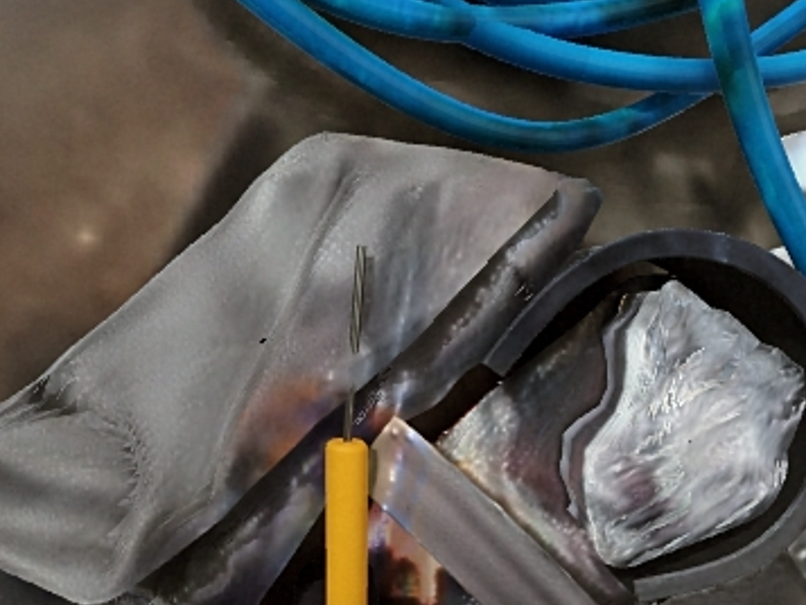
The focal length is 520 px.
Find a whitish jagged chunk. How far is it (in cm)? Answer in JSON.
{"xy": [757, 409], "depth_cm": 16.0}
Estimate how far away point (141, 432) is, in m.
0.13
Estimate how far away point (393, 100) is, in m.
0.15
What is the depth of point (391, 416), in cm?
15.0
